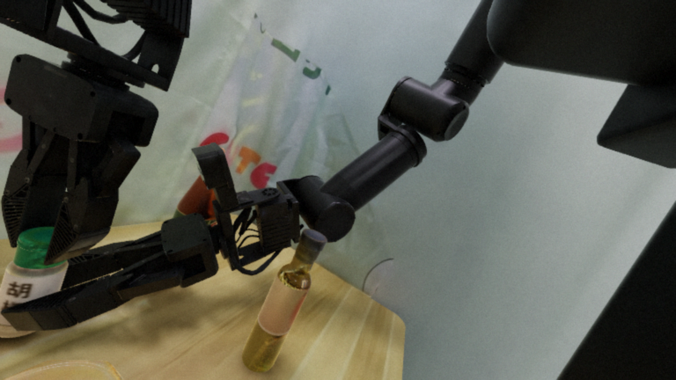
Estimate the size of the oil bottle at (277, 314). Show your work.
Physical span ≈ 14.9 cm
Edges: (252, 371), (301, 262)
Span in pixels = √((301 - 252)² + (371 - 262)²) = 120 px
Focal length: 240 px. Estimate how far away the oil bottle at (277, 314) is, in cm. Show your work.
Depth = focal length × physical span / span in pixels = 240 × 14.9 / 120 = 29.8 cm
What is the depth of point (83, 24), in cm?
18.8
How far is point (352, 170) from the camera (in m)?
0.393
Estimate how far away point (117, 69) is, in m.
0.200
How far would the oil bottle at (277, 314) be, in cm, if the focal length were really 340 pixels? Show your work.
Depth = focal length × physical span / span in pixels = 340 × 14.9 / 120 = 42.2 cm
